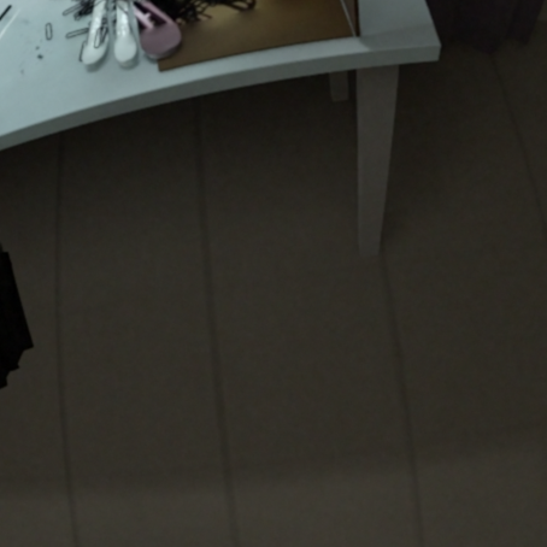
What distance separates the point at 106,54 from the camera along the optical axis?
51.2 cm

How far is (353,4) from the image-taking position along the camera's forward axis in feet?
1.41

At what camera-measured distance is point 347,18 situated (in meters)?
0.48

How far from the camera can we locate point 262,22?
0.49m

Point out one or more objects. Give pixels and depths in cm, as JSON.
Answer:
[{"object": "cardboard sheet", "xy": [264, 19], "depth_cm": 49.3}]

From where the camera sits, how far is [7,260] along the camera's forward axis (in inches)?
3.29

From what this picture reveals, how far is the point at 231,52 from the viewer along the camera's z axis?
486mm

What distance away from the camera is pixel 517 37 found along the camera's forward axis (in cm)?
125.3
